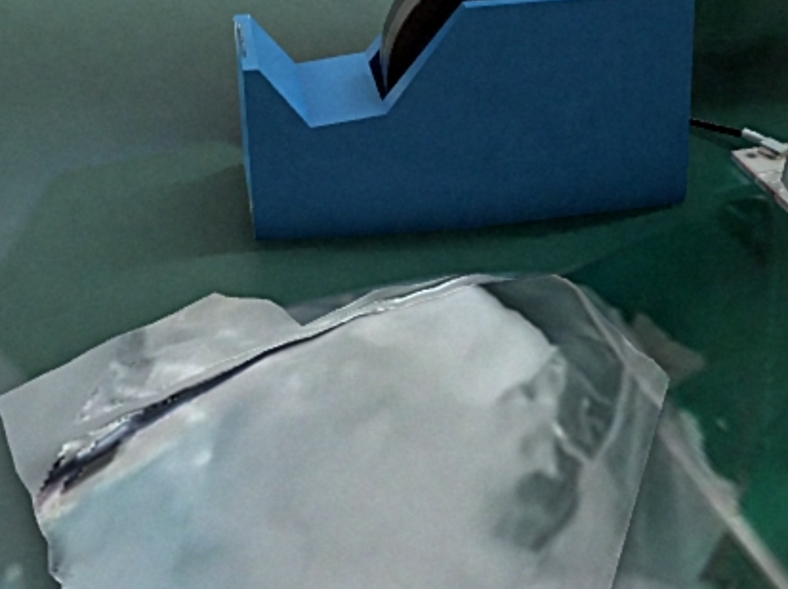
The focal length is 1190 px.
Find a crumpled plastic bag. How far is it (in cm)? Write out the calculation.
Location: (355, 488)
Opposite edges: (19, 474), (638, 488)
Apparent size = sqrt((638 - 19)**2 + (488 - 474)**2) = 619 px
Actual size ~ 19.4 cm
Depth = focal length * actual size / apparent size = 1190 * 19.4 / 619 = 37.3 cm
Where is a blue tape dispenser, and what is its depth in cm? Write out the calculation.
Location: (523, 67)
Opposite edges: (240, 122), (692, 68)
Apparent size = sqrt((692 - 240)**2 + (122 - 68)**2) = 455 px
Actual size ~ 18.5 cm
Depth = focal length * actual size / apparent size = 1190 * 18.5 / 455 = 48.4 cm
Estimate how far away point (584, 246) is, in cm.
49.9
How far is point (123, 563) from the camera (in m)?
0.341
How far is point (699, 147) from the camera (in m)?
0.569
